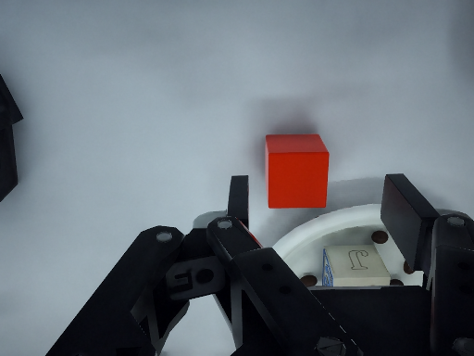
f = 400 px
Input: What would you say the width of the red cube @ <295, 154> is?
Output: about 1.2 inches
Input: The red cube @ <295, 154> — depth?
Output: about 7.4 inches
